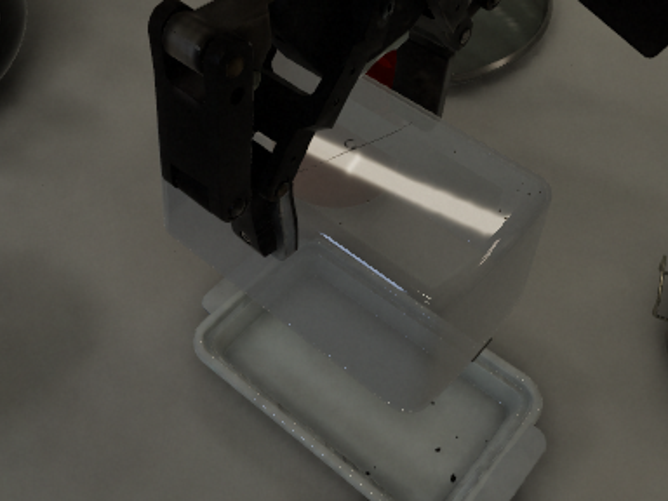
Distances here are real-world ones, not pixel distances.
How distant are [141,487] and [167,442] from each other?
2.4 centimetres

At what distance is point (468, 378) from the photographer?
15.14 inches

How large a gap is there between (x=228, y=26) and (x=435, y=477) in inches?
9.92

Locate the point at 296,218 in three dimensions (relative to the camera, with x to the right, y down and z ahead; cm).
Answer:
(-1.2, -1.1, 24.3)

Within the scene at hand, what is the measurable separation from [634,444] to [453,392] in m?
0.092

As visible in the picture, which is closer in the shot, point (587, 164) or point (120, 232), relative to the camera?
point (120, 232)

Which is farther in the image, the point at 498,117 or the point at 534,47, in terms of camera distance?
the point at 534,47

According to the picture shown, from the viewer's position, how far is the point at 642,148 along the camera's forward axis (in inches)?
19.66

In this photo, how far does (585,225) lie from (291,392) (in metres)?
0.212

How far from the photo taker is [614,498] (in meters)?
0.353

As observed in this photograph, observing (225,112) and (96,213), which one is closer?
(225,112)

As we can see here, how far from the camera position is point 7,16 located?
19.20 inches

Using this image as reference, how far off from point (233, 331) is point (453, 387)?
0.118m

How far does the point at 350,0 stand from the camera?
0.199 m

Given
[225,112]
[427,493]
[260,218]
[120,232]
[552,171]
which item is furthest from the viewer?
[552,171]

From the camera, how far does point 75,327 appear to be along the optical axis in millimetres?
401

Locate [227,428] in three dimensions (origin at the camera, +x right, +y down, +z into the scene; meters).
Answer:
(-0.053, 0.089, 0.368)

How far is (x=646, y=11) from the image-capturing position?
0.104m

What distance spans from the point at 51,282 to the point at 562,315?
0.289 m

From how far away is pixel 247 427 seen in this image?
0.369 metres

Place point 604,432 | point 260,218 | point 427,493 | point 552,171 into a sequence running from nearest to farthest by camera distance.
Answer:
point 260,218, point 427,493, point 604,432, point 552,171

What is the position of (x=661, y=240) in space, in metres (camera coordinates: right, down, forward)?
(0.198, -0.006, 0.451)

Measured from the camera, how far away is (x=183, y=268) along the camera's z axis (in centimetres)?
42.8
